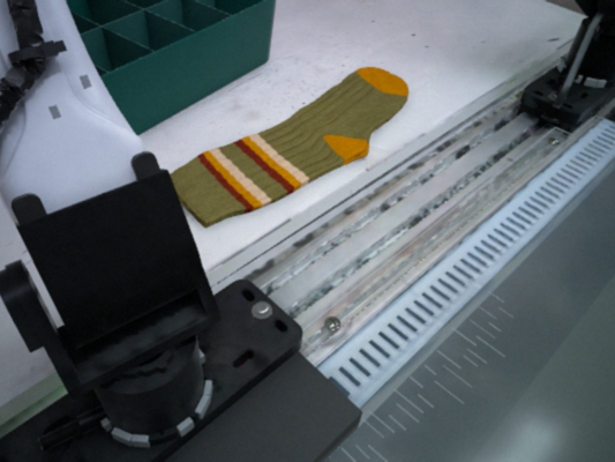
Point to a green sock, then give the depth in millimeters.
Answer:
(216, 187), 481 millimeters

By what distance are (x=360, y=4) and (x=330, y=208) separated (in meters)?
0.442

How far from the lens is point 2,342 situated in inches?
14.33

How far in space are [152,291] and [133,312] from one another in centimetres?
1.4

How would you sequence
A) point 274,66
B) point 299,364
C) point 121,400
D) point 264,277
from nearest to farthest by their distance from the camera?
1. point 121,400
2. point 299,364
3. point 264,277
4. point 274,66

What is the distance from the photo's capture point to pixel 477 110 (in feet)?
2.115

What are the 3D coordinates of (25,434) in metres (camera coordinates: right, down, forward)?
(-0.162, 0.118, 0.293)

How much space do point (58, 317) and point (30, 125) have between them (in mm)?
220

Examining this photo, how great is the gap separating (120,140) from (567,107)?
1.698ft

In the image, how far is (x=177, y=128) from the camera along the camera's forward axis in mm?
555

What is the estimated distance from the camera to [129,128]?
23.1 centimetres

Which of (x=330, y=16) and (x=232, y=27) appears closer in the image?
(x=232, y=27)

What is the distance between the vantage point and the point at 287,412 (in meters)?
0.326

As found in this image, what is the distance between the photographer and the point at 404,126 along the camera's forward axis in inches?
22.96

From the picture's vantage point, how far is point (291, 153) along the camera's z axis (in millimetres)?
525

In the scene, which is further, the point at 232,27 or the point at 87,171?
the point at 232,27

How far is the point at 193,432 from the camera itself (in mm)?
307

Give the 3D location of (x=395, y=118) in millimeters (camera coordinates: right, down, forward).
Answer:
(100, -129, 594)
